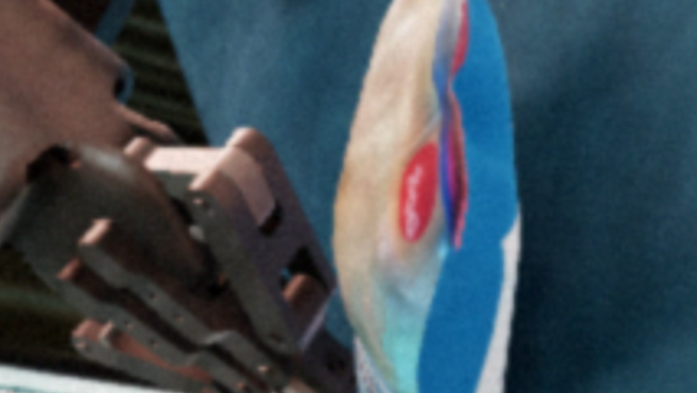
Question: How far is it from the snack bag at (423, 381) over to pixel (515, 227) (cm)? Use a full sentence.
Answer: Measured in 3D, the distance from the snack bag at (423, 381) to pixel (515, 227) is 4.2 centimetres.

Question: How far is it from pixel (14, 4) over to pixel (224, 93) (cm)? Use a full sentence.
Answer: Measured in 3D, the distance from pixel (14, 4) to pixel (224, 93) is 33.4 centimetres.

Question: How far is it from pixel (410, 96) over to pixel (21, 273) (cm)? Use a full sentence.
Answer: Measured in 3D, the distance from pixel (410, 96) to pixel (21, 273) is 94.0 centimetres.

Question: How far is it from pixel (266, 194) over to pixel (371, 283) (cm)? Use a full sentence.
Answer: Measured in 3D, the distance from pixel (266, 194) to pixel (371, 283) is 6.7 centimetres.

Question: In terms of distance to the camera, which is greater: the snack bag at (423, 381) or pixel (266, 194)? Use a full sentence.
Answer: Between the snack bag at (423, 381) and pixel (266, 194), the more distant from the lens is pixel (266, 194).

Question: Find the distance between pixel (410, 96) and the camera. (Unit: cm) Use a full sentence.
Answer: From the viewpoint of this photo, pixel (410, 96) is 21.6 centimetres away.

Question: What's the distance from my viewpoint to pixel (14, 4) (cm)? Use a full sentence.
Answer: Pixel (14, 4) appears at a camera distance of 28.8 centimetres.

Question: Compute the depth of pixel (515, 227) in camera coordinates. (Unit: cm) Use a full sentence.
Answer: Measured from the camera, pixel (515, 227) is 21.4 centimetres away.

